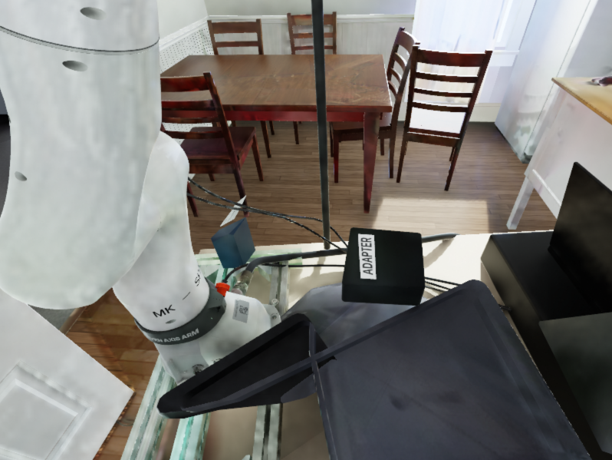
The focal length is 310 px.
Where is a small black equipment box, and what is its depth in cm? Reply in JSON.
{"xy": [382, 260], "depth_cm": 51.0}
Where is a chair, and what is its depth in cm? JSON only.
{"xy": [201, 146], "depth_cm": 201.3}
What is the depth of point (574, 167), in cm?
53.6
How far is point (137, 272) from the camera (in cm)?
41.0
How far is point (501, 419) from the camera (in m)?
0.388
